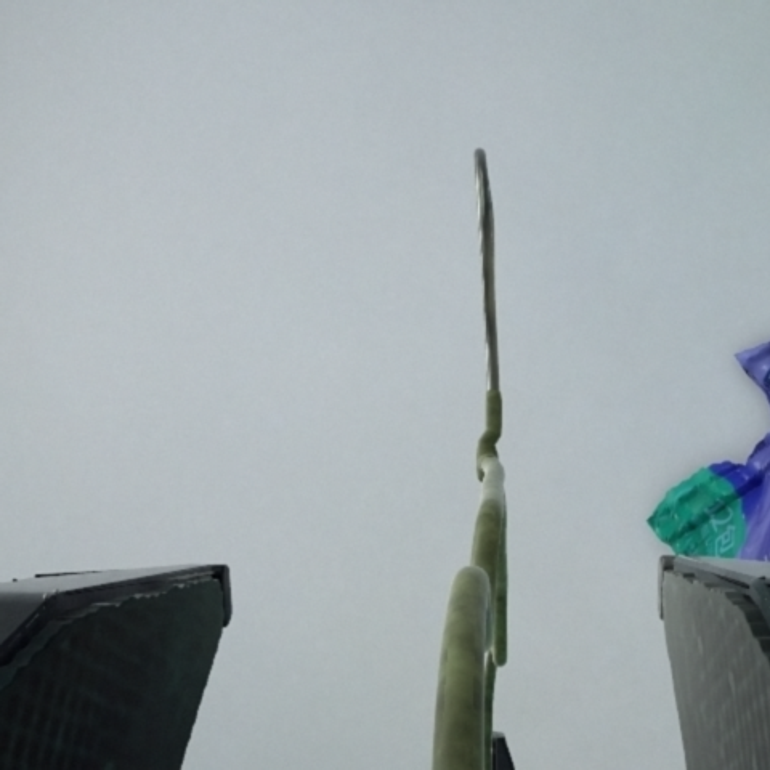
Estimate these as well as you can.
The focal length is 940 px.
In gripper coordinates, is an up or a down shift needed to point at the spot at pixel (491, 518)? It's down in the gripper's frame.
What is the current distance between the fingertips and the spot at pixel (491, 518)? 5.8 centimetres, roughly.
